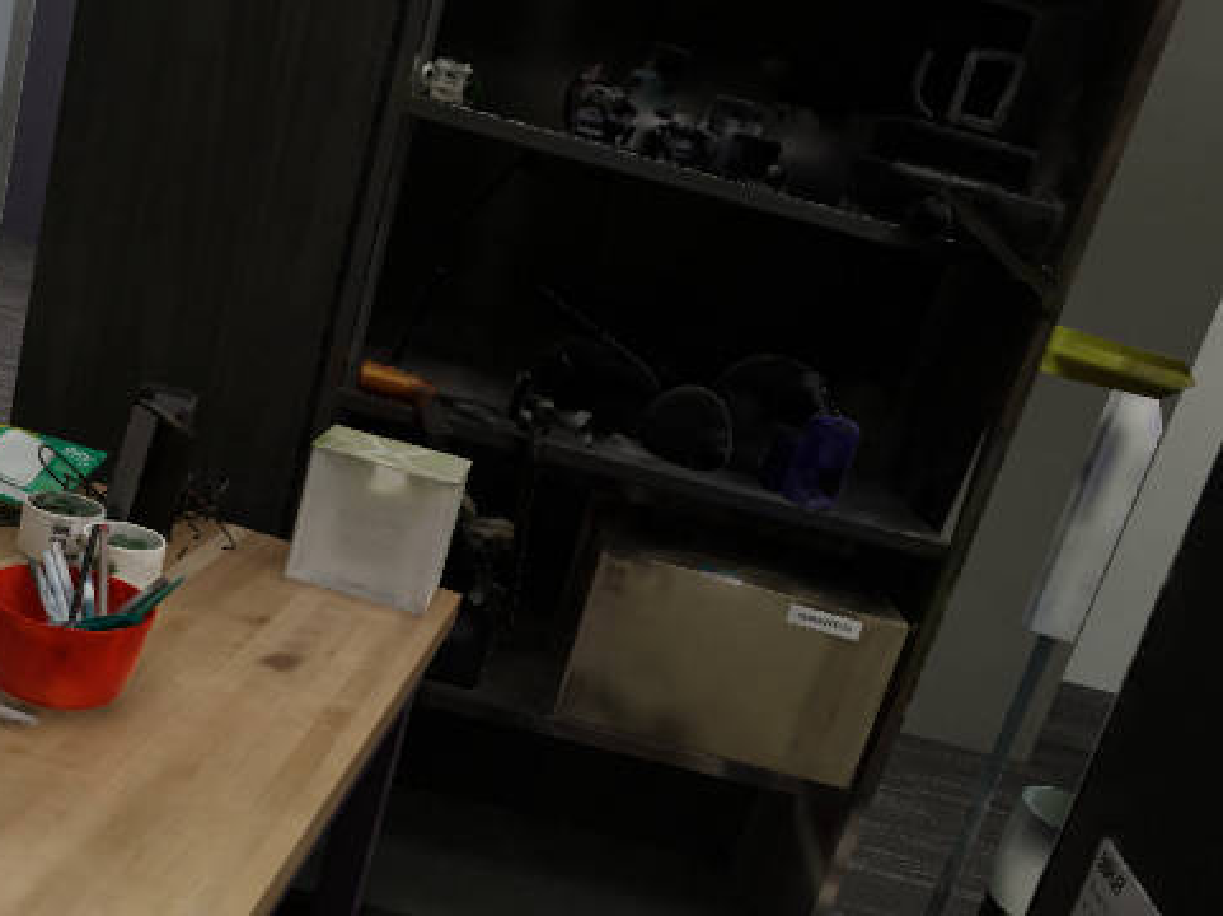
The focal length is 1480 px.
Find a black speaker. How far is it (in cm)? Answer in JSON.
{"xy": [143, 505], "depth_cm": 148.3}
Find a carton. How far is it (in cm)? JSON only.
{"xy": [799, 685], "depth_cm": 210.4}
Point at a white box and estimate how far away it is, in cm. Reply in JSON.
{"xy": [380, 527], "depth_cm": 158.5}
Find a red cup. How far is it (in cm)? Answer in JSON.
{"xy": [85, 667], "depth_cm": 115.9}
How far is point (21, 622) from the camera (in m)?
1.137
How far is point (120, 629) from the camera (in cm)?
120.6
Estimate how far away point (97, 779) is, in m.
1.098
